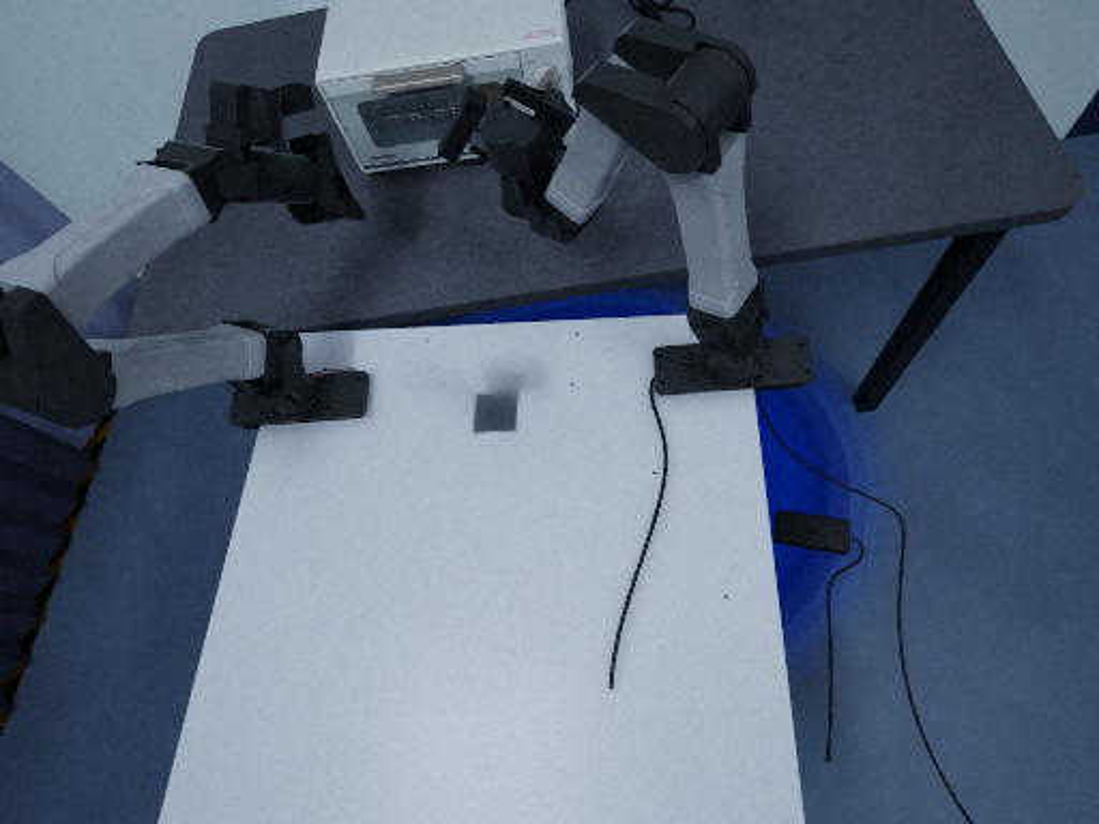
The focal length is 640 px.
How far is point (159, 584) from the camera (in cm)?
165.3
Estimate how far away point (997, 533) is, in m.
1.418
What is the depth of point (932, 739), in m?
1.274
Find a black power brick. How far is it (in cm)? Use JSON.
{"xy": [803, 526], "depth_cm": 144.5}
